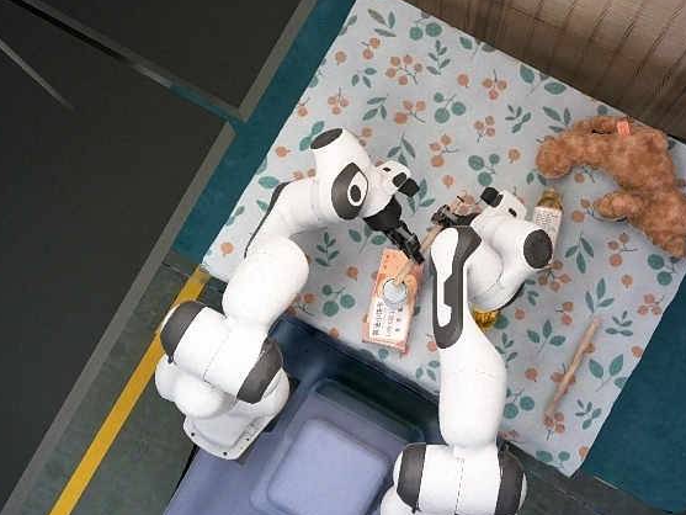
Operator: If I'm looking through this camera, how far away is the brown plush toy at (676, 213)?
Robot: 302 centimetres
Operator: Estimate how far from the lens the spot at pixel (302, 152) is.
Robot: 318 centimetres
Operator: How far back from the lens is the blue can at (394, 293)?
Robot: 294 centimetres
